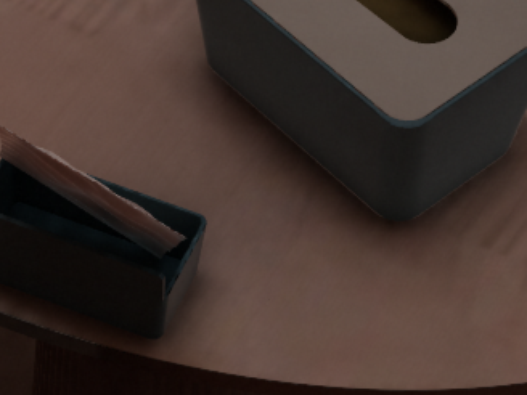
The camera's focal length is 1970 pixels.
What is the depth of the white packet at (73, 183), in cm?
92.8
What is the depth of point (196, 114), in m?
1.044
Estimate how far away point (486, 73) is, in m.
0.939
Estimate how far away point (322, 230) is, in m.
0.999
